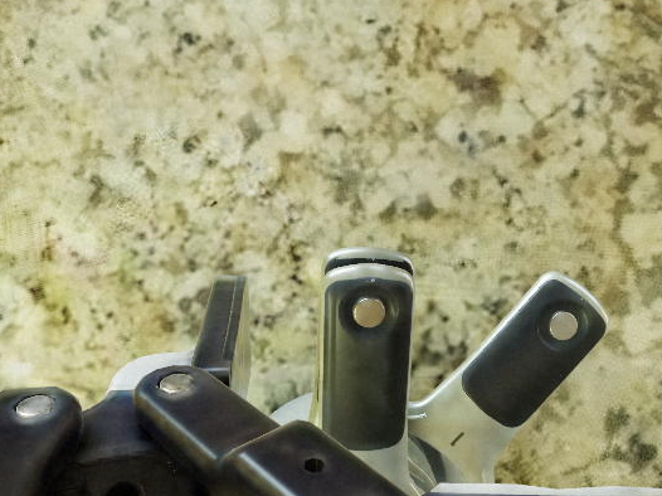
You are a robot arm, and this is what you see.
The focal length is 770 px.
In this picture, how far from the camera is the large silver measuring cup seen at [480, 416]?
Answer:
0.230 metres
Depth to the spot at [451, 387], please.
Answer:
0.230 metres
Camera distance of the spot at [512, 242]?
Answer:
0.273 metres
